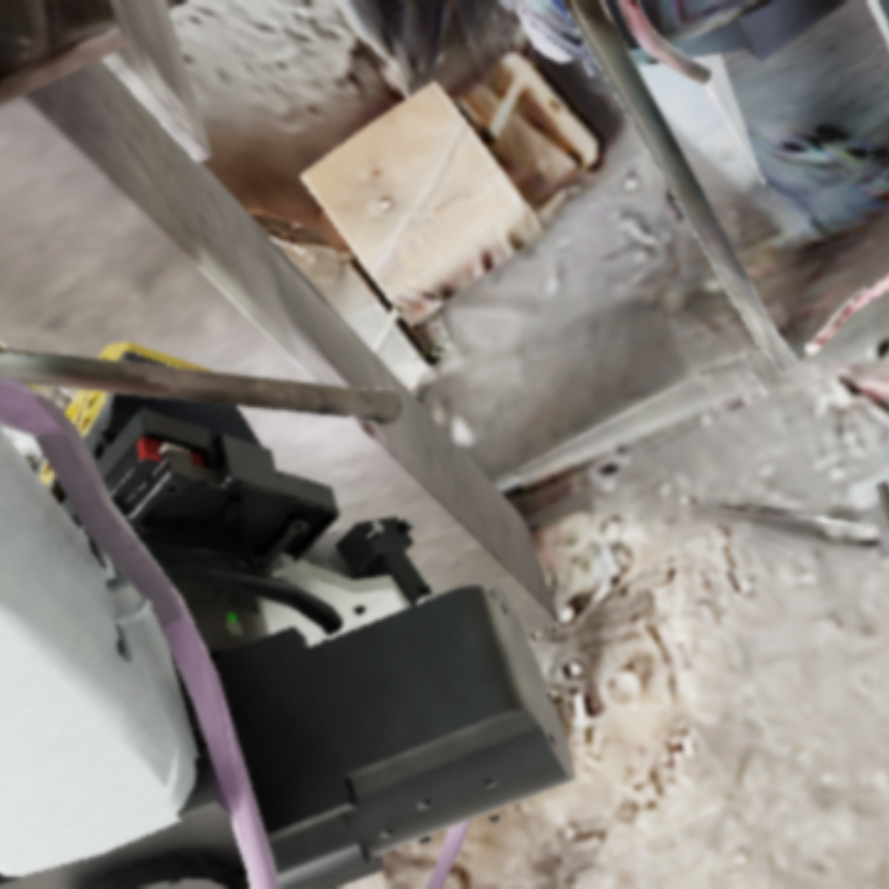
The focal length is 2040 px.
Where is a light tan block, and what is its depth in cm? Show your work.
Position in the image: (438, 188)
Edge pixels: (368, 125), (478, 281)
Span in the image = √((478 - 368)² + (281 - 125)²) = 191 px
Physical span ≈ 13.1 cm
Distance = focal length × physical span / span in the image = 2040 × 13.1 / 191 = 139.9 cm
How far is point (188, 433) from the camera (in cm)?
59.5
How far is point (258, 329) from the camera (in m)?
0.86
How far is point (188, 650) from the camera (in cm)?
43.3
